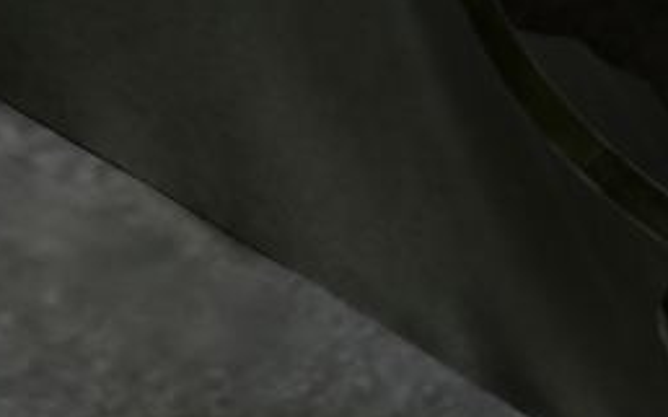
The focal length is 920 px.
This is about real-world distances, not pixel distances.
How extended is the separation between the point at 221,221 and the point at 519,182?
144mm

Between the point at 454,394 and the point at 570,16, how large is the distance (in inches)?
34.43

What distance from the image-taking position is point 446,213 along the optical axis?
190 millimetres

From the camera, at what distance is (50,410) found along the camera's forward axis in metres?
0.148

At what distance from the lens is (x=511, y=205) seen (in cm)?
23.8

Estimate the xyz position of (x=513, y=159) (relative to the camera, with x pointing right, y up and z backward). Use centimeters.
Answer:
(4.9, 1.4, -26.1)

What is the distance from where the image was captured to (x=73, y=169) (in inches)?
4.48

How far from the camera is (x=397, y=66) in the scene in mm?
225

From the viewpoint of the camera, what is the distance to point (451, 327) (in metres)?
0.158

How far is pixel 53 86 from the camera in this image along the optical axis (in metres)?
0.113

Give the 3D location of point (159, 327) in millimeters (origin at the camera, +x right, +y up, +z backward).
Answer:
(-27, -18, -137)

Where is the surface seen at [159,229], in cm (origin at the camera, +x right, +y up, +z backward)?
(-2.4, -0.3, -12.3)

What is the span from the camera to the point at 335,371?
0.490ft

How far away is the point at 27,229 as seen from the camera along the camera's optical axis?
12.1 centimetres
